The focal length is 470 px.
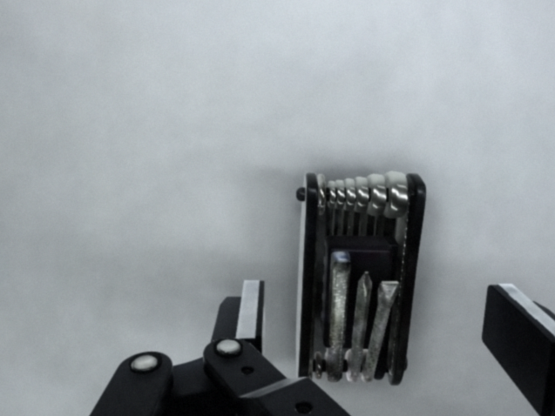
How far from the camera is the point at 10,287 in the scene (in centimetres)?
20.1

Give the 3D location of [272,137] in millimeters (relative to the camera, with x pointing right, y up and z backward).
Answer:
(-2, 27, -184)

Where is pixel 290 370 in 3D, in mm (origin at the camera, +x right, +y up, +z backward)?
(6, -73, -213)

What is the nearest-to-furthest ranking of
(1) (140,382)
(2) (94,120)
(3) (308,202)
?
(1) (140,382) < (3) (308,202) < (2) (94,120)

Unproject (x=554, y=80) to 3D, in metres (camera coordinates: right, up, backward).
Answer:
(0.105, 0.048, -0.178)

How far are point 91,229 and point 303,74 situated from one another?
106 millimetres

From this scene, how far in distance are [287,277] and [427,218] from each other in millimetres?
63

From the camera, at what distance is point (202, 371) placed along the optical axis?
4.40 inches

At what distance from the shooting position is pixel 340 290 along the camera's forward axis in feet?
0.541

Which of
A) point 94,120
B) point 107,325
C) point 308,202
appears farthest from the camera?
point 107,325

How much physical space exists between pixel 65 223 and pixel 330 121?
0.115m

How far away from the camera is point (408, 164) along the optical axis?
0.614 feet

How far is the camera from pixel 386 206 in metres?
0.169

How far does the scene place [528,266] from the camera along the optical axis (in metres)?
0.200

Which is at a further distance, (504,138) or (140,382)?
(504,138)

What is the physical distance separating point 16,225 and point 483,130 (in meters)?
0.191

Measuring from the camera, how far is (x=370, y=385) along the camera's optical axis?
21.6 centimetres

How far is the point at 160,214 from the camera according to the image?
7.57 inches

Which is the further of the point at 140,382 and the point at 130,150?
the point at 130,150

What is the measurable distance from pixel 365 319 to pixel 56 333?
0.444 ft

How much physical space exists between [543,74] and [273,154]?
0.348ft

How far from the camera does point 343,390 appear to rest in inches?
8.51

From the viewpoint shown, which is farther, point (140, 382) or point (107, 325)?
point (107, 325)
